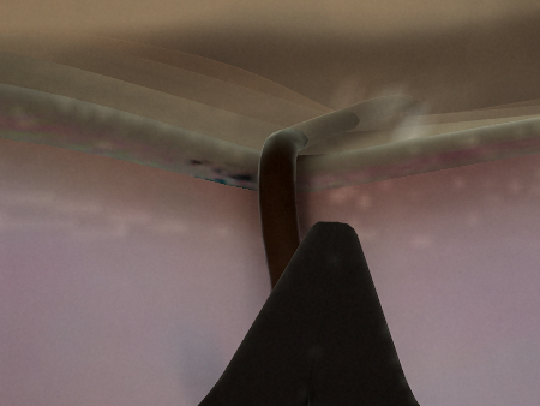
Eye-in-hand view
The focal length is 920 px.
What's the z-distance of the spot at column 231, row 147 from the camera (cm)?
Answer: 16.3
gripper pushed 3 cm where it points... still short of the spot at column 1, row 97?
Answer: yes
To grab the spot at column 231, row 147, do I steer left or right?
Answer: left
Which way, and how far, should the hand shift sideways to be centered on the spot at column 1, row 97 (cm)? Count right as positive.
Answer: -6.0
